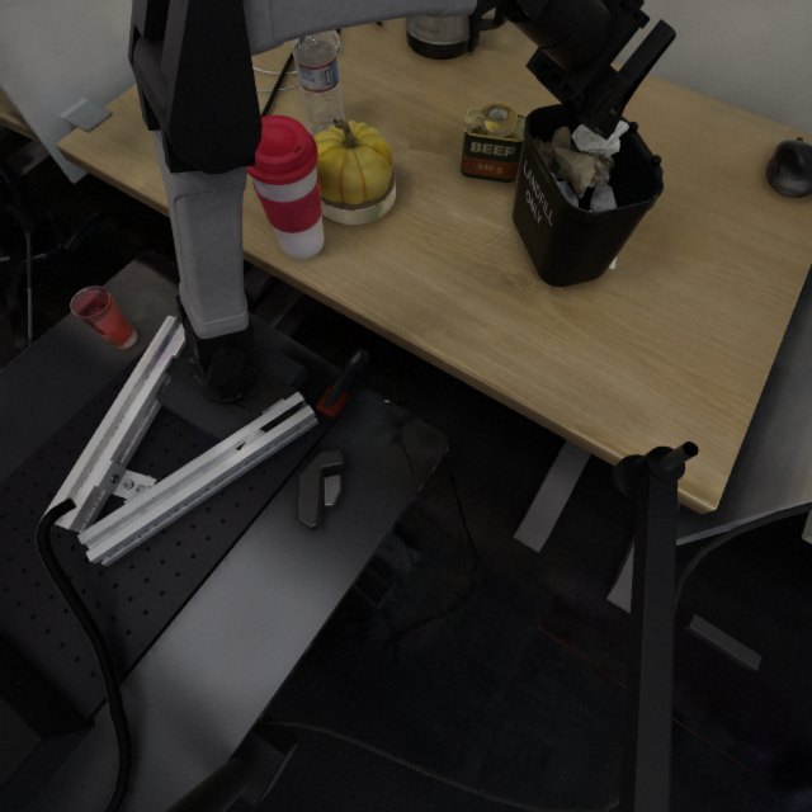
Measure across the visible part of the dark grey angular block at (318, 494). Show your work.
Actual span ≈ 10.0 cm
Opposite edges: (313, 530), (325, 451)
Span in the image = √((325 - 313)² + (530 - 451)²) = 80 px
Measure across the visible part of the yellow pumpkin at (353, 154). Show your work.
Actual span ≈ 12.4 cm
Opposite edges: (351, 120), (358, 203)
Span in the image = √((358 - 351)² + (203 - 120)²) = 83 px
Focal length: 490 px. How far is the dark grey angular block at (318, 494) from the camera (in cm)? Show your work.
Distance from the camera = focal length · actual span / span in the image = 490 · 10.0 / 80 = 61.2 cm
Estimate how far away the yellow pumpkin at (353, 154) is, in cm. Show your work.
Distance from the camera = focal length · actual span / span in the image = 490 · 12.4 / 83 = 73.2 cm
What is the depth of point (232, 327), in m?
0.522
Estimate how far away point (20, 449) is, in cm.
66.3
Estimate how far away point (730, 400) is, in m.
0.656
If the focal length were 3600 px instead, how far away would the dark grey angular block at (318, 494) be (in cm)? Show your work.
Distance from the camera = focal length · actual span / span in the image = 3600 · 10.0 / 80 = 450.0 cm
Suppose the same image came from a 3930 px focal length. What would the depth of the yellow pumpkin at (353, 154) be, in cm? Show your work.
Distance from the camera = focal length · actual span / span in the image = 3930 · 12.4 / 83 = 587.1 cm
